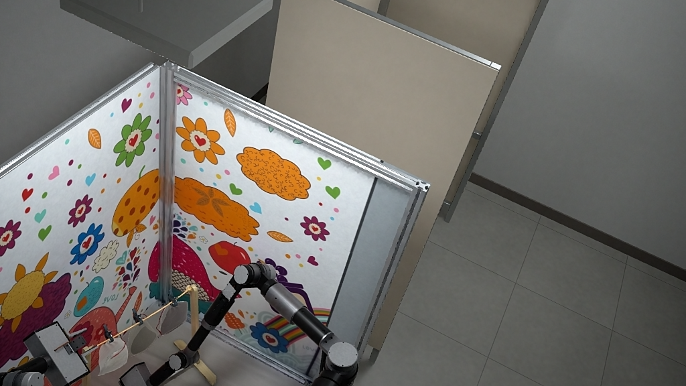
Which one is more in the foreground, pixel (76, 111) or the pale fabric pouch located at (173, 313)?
The pale fabric pouch located at (173, 313).

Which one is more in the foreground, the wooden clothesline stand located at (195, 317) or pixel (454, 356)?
The wooden clothesline stand located at (195, 317).

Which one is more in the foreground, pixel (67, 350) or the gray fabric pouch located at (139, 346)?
Pixel (67, 350).

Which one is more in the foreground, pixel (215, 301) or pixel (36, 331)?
Pixel (36, 331).

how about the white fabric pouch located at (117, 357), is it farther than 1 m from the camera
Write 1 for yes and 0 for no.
1

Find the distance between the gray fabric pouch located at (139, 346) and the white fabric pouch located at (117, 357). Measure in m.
0.07 m.

